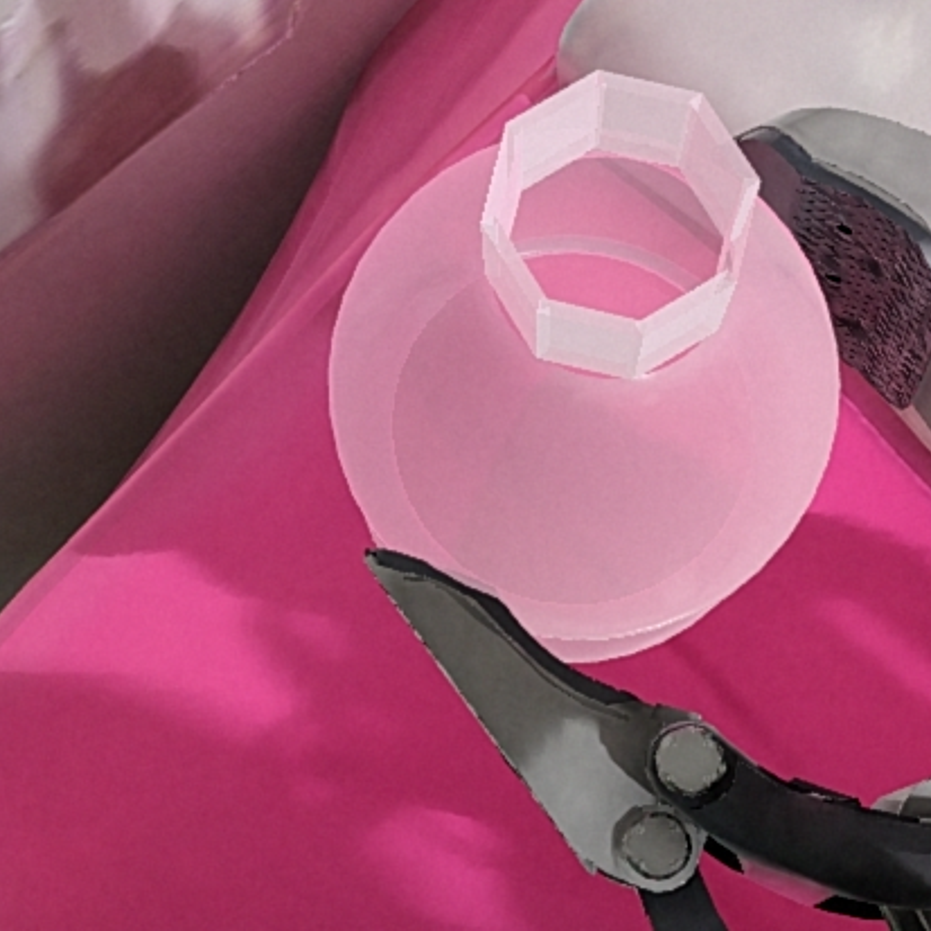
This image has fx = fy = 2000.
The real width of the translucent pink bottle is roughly 2.5in.
